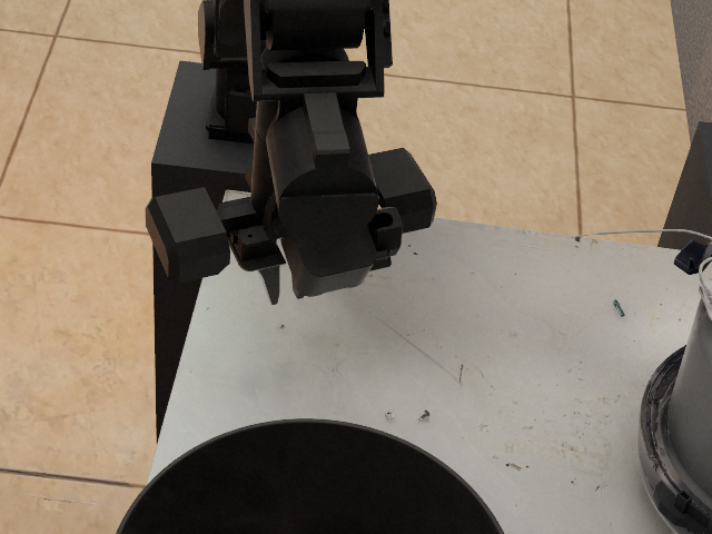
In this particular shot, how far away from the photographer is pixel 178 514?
2.472 feet

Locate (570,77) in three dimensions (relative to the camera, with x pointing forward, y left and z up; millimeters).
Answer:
(2370, -366, 324)

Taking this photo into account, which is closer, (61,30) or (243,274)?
(243,274)

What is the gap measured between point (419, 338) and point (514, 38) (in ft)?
4.976

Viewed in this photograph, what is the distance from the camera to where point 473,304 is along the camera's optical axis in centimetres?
103.4

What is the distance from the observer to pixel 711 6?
7.351 ft

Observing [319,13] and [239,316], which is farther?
[239,316]

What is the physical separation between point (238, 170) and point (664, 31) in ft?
5.087

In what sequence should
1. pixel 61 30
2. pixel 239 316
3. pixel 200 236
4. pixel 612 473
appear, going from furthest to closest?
pixel 61 30, pixel 239 316, pixel 612 473, pixel 200 236

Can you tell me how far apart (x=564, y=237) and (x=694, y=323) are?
0.848 ft

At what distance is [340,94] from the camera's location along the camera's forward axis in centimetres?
79.1

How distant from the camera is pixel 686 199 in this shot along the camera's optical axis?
1233 mm

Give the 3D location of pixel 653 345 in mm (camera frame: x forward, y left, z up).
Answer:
(1021, -219, -58)

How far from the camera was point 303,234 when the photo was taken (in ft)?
2.589

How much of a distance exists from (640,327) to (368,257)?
0.907 ft

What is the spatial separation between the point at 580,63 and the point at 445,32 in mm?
240

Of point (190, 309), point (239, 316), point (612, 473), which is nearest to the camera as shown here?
point (612, 473)

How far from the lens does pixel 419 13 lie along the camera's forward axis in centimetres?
245.9

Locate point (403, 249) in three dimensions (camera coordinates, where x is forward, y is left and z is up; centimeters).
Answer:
(106.9, -3.6, 1.3)

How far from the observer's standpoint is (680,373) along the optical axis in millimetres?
874

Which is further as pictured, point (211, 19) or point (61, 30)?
point (61, 30)

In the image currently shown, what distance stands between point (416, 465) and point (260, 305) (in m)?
0.295

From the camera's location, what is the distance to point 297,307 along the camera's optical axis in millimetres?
1016
